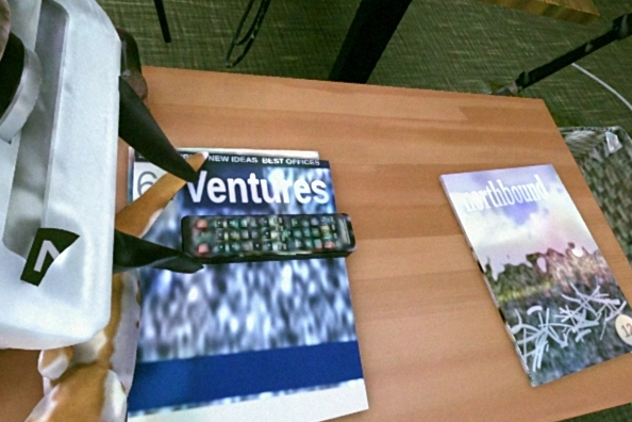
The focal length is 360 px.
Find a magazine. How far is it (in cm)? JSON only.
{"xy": [514, 237], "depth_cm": 44.8}
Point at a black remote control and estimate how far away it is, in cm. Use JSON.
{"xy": [197, 237], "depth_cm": 32.1}
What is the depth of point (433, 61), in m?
1.340
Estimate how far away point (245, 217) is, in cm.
34.0
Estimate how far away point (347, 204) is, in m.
0.411
